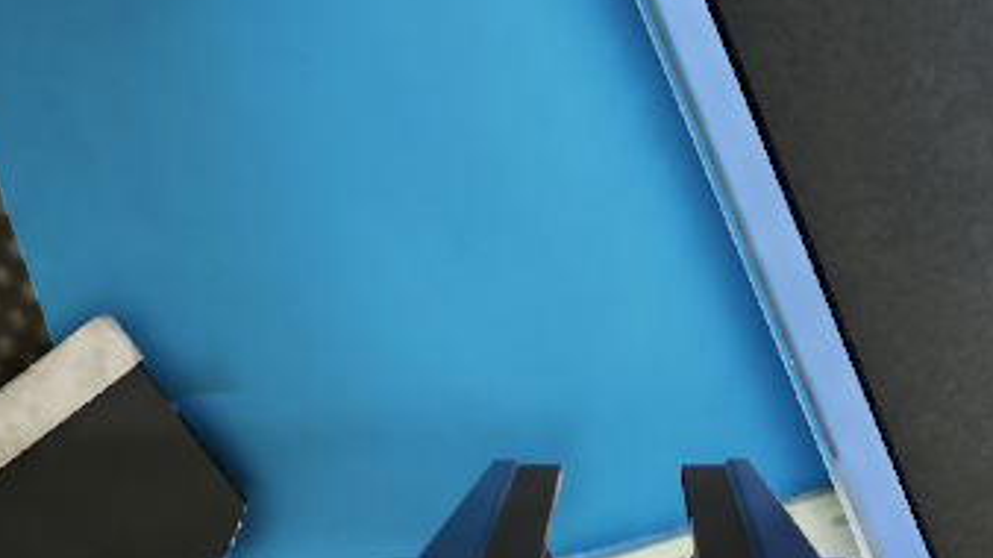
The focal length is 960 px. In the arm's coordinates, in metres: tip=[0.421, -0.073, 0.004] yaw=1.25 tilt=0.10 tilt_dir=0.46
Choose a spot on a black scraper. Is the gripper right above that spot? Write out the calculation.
Black scraper: at (77, 483)
Where the gripper would land: (607, 431)
Error right in the picture ~ -0.112 m
Error up in the picture ~ -0.007 m
Picture right, in the arm's axes = (cos(yaw), sin(yaw)) = (cos(1.25), sin(1.25)) = (0.315, 0.949)
Picture up, in the arm's axes = (-sin(yaw), cos(yaw)) = (-0.949, 0.315)
Move = error right * picture right + error up * picture up = -0.112 * (0.315, 0.949) + (-0.007) * (-0.949, 0.315) = (-0.029, -0.108) m
Goal = tip + move = (0.421, -0.073) + (-0.029, -0.108) = (0.392, -0.181) m
Distance to move = sqrt((-0.029)**2 + (-0.108)**2) = 0.112 m
Lined up (within 0.02 m)? 0.112 >= 0.02, so no
